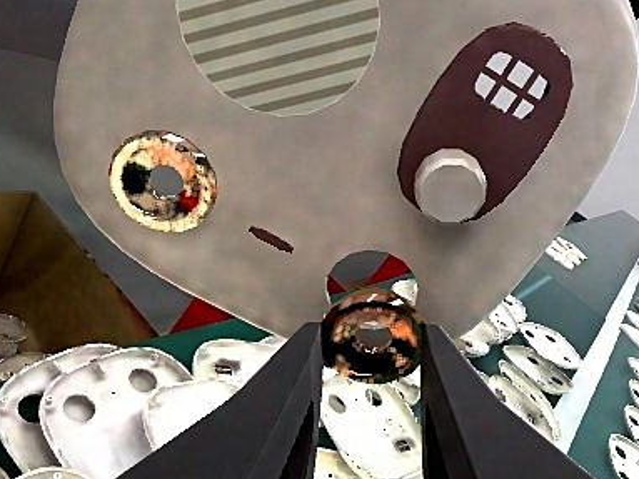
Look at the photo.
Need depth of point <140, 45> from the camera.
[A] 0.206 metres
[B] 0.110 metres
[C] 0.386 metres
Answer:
B
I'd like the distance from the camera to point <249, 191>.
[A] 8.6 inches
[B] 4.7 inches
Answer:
B
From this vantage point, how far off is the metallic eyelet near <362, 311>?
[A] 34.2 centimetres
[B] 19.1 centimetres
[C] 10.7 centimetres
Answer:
C
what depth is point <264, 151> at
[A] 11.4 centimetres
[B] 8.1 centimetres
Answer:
A
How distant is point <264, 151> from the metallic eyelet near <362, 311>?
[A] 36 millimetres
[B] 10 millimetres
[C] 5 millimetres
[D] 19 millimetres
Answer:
A
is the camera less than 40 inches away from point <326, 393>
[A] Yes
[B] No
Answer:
A
